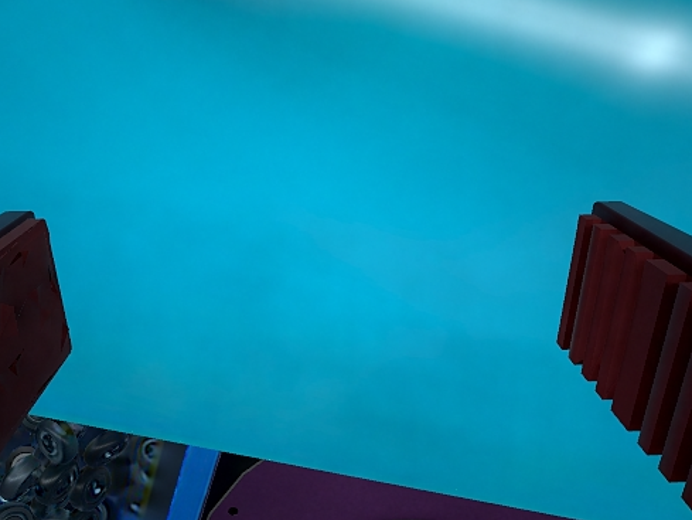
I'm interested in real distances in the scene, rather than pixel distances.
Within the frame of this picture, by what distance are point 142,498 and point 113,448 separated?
62 mm

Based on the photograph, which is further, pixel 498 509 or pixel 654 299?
pixel 498 509

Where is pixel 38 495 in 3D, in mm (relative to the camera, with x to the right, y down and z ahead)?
(-215, 164, 381)

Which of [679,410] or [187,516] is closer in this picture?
[679,410]

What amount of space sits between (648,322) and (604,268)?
0.035ft

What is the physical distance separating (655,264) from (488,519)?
743 millimetres

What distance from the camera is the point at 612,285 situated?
0.234ft

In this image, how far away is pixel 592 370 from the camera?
0.250 ft

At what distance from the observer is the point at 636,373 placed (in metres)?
0.066

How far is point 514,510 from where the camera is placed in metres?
0.716

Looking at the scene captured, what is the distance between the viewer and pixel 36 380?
69 millimetres

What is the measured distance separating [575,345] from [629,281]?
0.016 metres

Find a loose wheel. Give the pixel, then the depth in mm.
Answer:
(53, 432), 374 mm

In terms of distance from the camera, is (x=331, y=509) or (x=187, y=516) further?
(x=331, y=509)

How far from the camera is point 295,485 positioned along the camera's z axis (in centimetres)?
68.1

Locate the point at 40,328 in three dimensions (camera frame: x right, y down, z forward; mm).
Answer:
(-40, 9, 72)

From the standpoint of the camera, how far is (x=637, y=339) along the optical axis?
0.216 ft

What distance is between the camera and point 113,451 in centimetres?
42.3
